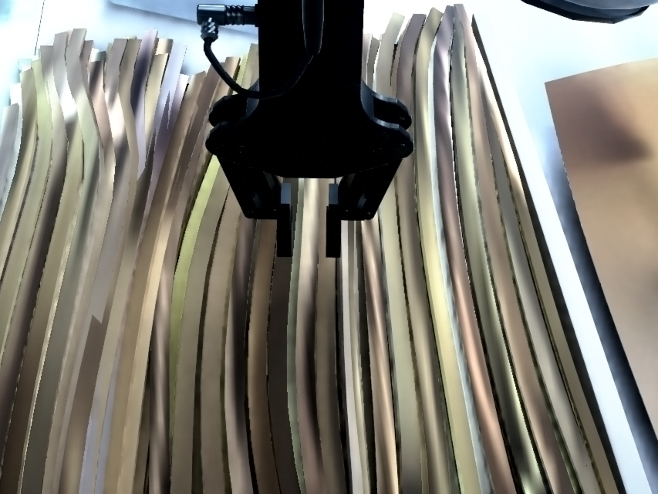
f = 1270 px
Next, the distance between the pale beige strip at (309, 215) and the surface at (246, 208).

7.6 cm

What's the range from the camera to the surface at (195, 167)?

68.2 cm

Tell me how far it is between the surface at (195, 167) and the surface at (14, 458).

20.5 cm

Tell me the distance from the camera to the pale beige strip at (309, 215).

65.1 cm

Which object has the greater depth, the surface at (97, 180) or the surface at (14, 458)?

the surface at (97, 180)

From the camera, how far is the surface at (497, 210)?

65.2 cm

